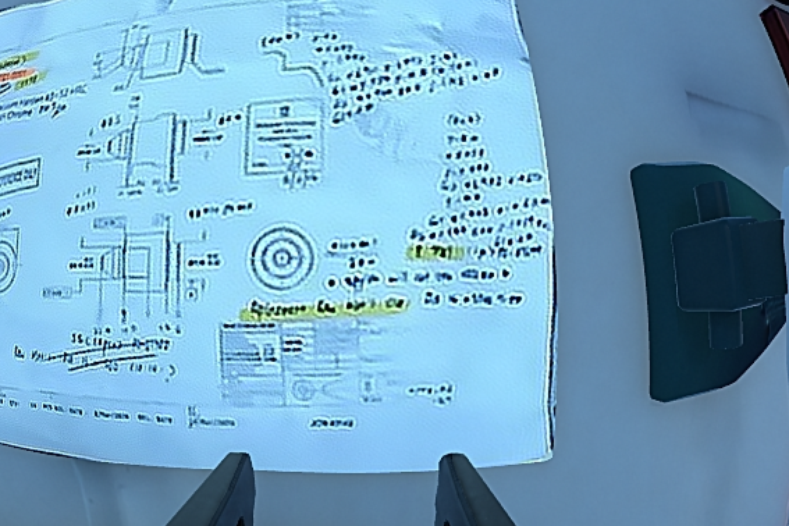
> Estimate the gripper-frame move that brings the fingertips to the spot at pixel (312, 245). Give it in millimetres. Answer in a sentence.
Measured from the fingertips in the gripper frame, the spot at pixel (312, 245) lies 13mm to the left, 20mm up and 79mm forward.
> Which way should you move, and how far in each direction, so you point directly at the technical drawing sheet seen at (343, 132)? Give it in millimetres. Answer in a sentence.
To face the technical drawing sheet seen at (343, 132) head-on, the hand should translate 3mm to the left and 56mm up.
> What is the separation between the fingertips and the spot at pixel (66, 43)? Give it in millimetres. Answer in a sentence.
The spot at pixel (66, 43) sits 213mm from the gripper's fingertips.
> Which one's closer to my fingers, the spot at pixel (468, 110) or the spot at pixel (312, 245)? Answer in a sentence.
Relative to the fingertips, the closer of the spot at pixel (468, 110) and the spot at pixel (312, 245) is the spot at pixel (312, 245).
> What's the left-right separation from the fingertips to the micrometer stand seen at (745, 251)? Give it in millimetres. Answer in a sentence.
Measured sideways from the fingers, the position of the micrometer stand seen at (745, 251) is 137mm to the right.
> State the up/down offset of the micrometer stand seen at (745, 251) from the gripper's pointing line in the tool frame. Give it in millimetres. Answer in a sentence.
The gripper-frame vertical offset from the gripper line to the micrometer stand seen at (745, 251) comes out to 43mm up.
